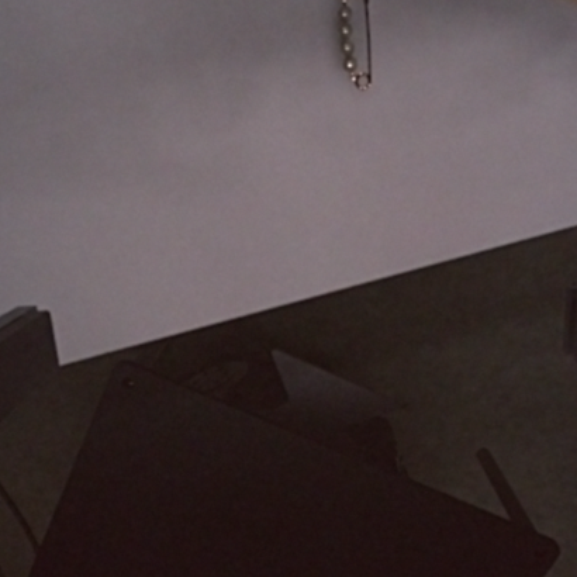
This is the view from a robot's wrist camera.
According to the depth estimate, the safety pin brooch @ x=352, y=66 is 8 in from the camera.
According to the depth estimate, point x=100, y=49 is 8 in from the camera.
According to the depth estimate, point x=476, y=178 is 8 in from the camera.
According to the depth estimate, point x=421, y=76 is 8 in from the camera.
